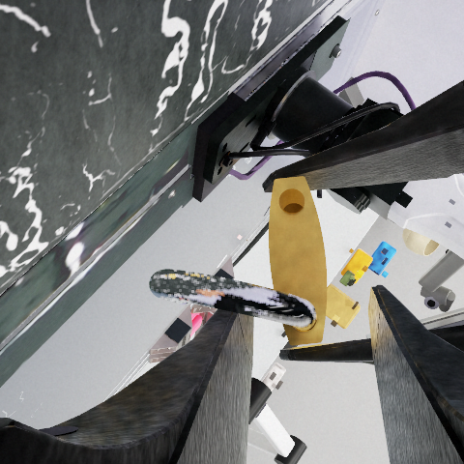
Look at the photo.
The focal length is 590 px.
<question>If you want to line up with the point at (71, 213), is it a left or a right move?</question>
<answer>left</answer>
<question>How far away is the point at (184, 116) from the hand's fingertips? Use inches. Leave out the unit.</question>
<answer>12.2</answer>
<question>Looking down from my wrist, is the point at (74, 216) off to my left?</question>
<answer>yes</answer>
